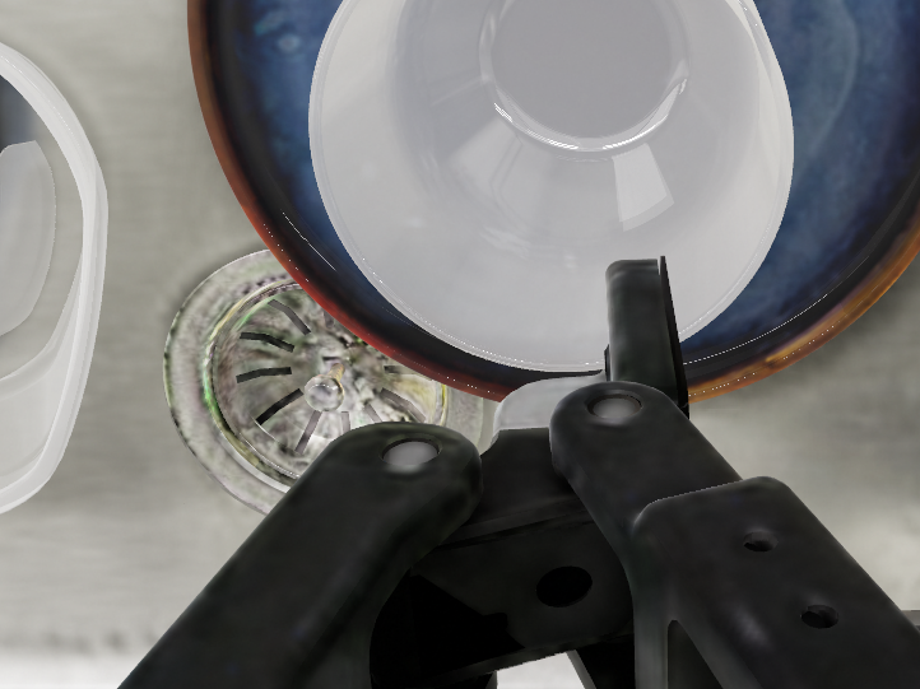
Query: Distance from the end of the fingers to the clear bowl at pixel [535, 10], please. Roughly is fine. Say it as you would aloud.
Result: twenty-three centimetres
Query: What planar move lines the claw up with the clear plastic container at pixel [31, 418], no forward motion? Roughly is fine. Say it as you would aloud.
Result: left twenty-one centimetres and down fourteen centimetres
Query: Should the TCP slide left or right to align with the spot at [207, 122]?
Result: left
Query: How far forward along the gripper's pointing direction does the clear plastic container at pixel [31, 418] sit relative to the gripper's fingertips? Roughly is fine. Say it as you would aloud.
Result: twenty-four centimetres
